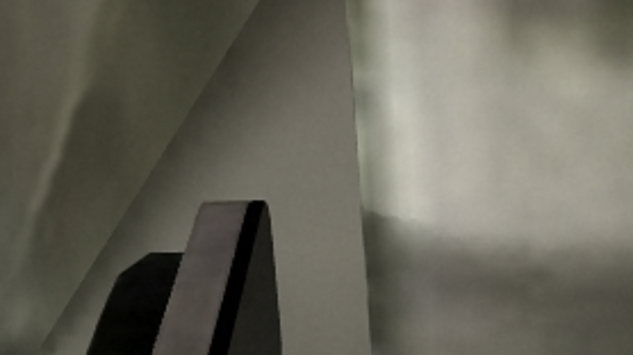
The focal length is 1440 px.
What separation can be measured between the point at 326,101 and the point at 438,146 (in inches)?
5.88

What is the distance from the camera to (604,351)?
0.156m

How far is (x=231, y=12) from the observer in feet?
1.004

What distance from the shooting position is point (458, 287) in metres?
0.153

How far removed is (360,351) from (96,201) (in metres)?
0.055

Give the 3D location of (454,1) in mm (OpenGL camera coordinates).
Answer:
(13, 16, -131)

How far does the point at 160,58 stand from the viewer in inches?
10.75

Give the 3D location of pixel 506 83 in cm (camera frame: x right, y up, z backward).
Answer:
(1.8, 0.9, -13.6)

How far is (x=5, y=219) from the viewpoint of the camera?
22.4 cm

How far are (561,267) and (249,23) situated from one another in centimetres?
17.6

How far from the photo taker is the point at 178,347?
0.119 meters

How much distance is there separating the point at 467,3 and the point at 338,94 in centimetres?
16.1

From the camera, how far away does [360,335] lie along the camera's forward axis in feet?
0.776

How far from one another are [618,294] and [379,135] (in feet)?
0.104

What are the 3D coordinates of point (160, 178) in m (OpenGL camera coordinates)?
(-0.029, 0.000, -0.274)

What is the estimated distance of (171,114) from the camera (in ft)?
0.925

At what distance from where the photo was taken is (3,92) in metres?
0.218
